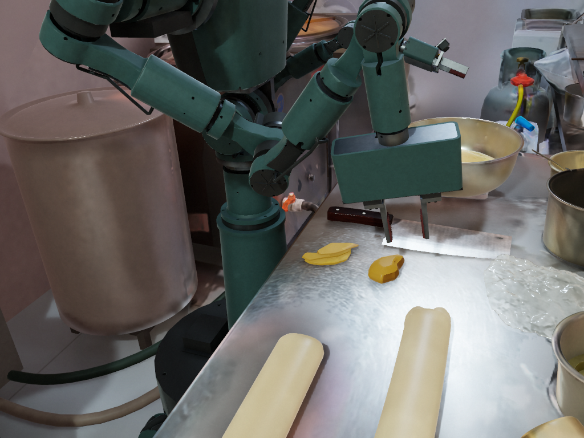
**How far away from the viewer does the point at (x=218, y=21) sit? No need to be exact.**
It's about 92 cm away.

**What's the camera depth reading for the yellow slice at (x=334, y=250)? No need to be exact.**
I'd estimate 84 cm.

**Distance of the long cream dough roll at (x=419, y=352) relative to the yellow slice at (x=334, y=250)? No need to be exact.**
Straight line: 27 cm.

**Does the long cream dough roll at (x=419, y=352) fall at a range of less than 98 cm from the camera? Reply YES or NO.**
YES

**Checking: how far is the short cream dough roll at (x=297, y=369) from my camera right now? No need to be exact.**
Approximately 59 cm.

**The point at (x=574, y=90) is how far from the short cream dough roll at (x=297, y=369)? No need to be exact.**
Approximately 198 cm.

